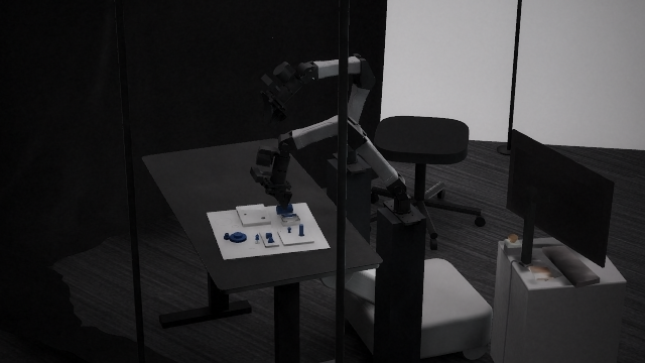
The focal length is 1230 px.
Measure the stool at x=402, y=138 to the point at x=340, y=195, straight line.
approximately 2.88 m
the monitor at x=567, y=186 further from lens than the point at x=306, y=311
nope
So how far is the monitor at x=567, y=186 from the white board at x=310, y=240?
approximately 0.95 m
